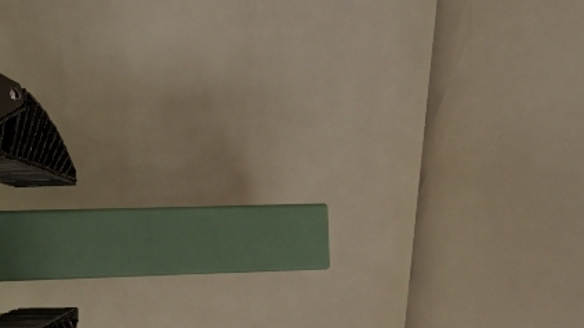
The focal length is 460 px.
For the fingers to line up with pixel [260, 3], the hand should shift 8.5 centimeters right.
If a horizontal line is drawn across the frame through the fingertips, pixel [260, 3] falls above it.
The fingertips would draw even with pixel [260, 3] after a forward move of 12.5 centimeters.
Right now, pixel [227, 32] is 20.2 centimeters from the gripper tips.
